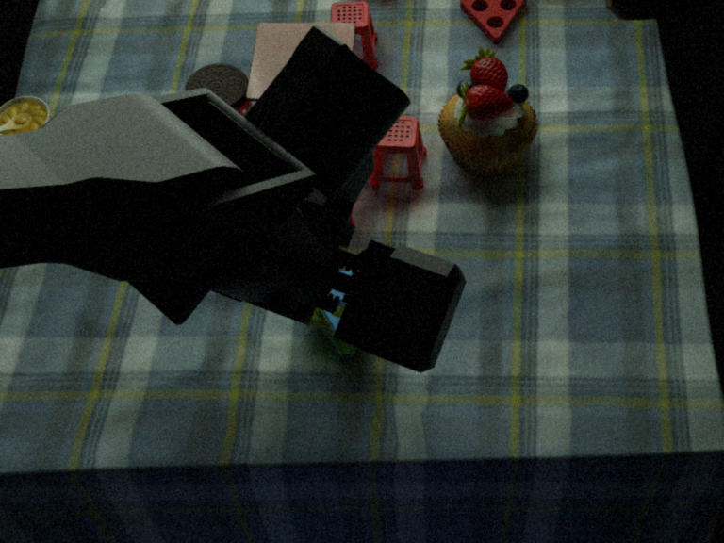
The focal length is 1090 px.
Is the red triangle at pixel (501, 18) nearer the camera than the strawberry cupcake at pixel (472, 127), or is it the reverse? Closer: the strawberry cupcake
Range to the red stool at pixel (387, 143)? The camera is 74.6 cm from the red stool at pixel (387, 143).
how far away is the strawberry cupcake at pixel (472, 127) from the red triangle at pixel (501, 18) About 15.4 cm.
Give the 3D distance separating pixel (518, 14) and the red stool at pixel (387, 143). They're about 19.6 cm apart.
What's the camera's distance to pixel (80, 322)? Roughly 73.0 cm from the viewpoint.
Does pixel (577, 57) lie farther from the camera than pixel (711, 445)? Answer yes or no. Yes
